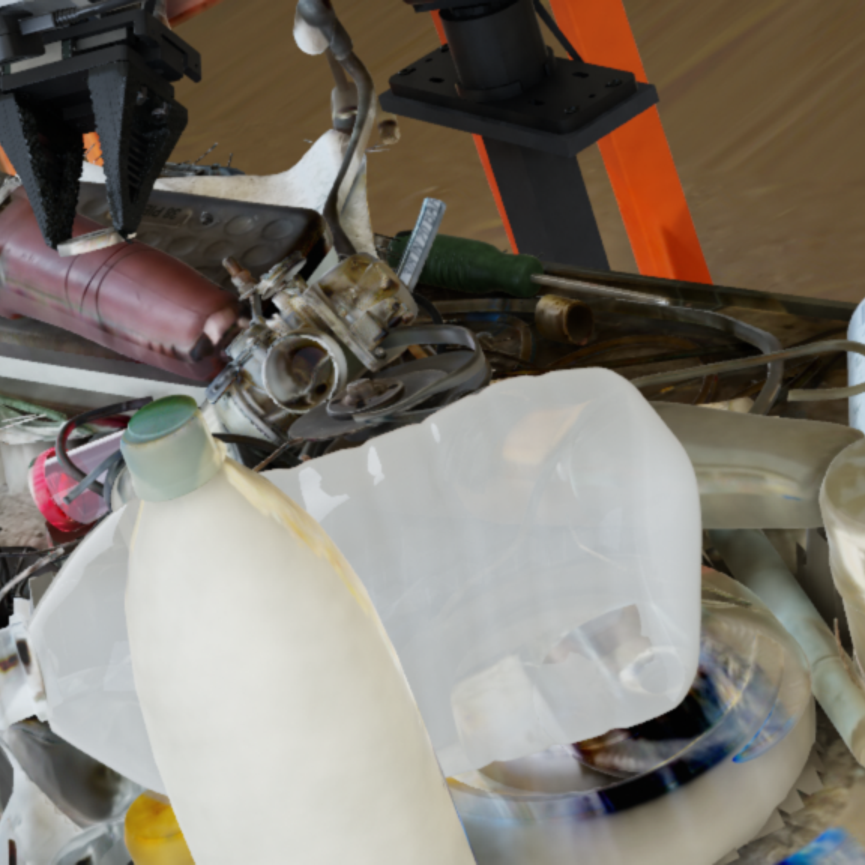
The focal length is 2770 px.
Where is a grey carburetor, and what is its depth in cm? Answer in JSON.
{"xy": [346, 301], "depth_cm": 145.8}
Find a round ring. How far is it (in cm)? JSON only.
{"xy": [711, 687], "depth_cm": 118.3}
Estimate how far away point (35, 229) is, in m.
1.59
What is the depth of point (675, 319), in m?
1.54
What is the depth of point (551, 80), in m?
1.85
